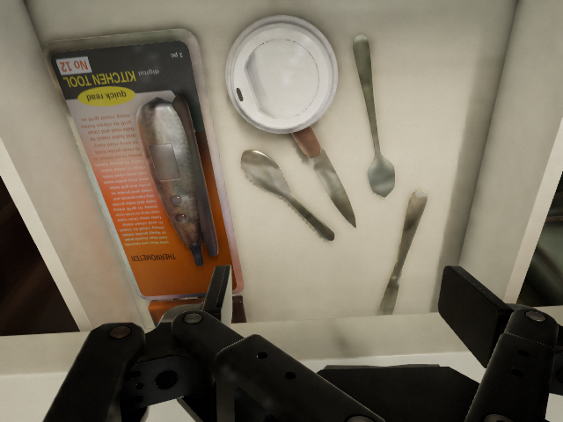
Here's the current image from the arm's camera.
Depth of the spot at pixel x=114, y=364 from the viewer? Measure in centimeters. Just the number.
9.0
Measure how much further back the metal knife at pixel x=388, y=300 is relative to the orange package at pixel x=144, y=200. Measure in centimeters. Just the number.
7.8
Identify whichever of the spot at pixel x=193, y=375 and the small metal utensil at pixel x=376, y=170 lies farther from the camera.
small metal utensil at pixel x=376, y=170
